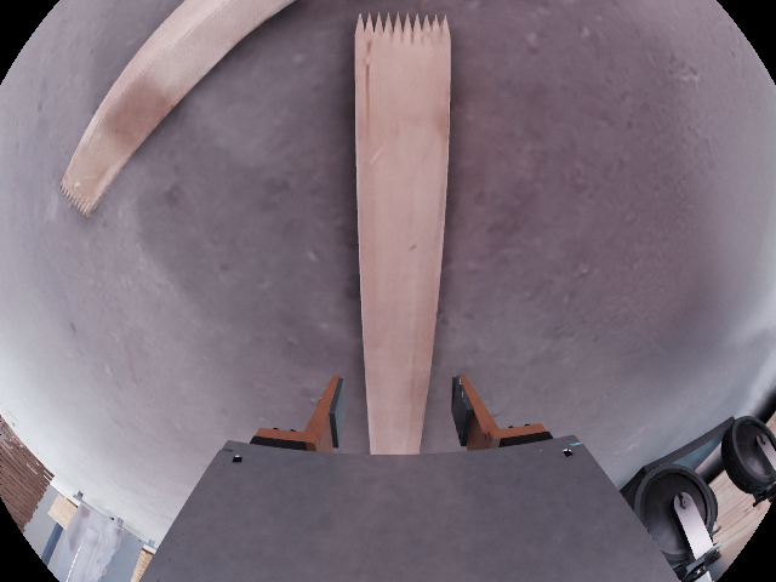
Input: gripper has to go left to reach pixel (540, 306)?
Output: no
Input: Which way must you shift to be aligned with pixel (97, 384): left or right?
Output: left
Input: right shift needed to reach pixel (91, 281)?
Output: no
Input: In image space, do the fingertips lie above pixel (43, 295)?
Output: no
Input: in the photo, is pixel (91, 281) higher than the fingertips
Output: yes
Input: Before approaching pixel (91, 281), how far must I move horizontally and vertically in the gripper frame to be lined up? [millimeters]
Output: 257 mm left, then 71 mm up
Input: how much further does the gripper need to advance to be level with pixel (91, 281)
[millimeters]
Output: 9 mm
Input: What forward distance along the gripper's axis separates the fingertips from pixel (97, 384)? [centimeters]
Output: 4.6 cm
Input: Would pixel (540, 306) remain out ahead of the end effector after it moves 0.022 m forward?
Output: no
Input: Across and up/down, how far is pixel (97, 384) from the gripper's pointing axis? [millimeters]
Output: 363 mm left, then 64 mm down
